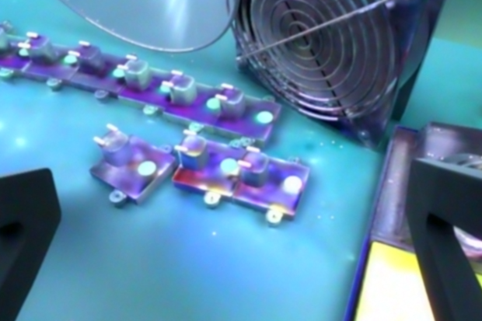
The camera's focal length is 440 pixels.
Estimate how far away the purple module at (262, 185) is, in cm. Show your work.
Physical span ≈ 3.7 cm
Endpoints: (239, 181), (303, 194)
Span in the image = √((303 - 239)² + (194 - 181)²) = 65 px
Depth = focal length × physical span / span in the image = 440 × 3.7 / 65 = 25.0 cm
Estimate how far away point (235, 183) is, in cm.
25.1
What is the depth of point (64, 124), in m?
0.29
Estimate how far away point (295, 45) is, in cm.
26.4
